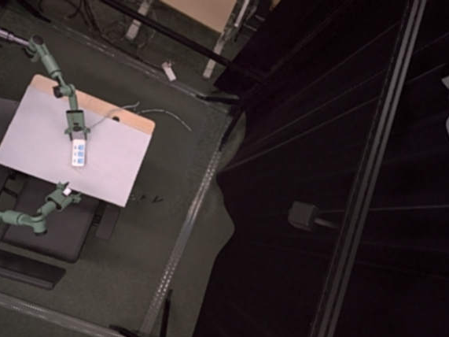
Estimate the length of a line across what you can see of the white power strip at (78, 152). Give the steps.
Physical span ~ 19.4 cm
Endpoints: (77, 168), (79, 137)
Span in the image = sqrt((79 - 77)**2 + (168 - 137)**2) = 31 px
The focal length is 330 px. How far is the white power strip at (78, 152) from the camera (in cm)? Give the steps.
Depth = focal length * physical span / span in the image = 330 * 19.4 / 31 = 206.5 cm
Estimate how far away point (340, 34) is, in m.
1.744
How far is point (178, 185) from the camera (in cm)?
280.8
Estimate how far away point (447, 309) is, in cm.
88.9
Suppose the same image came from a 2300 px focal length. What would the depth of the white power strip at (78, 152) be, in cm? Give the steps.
Depth = focal length * physical span / span in the image = 2300 * 19.4 / 31 = 1439.4 cm
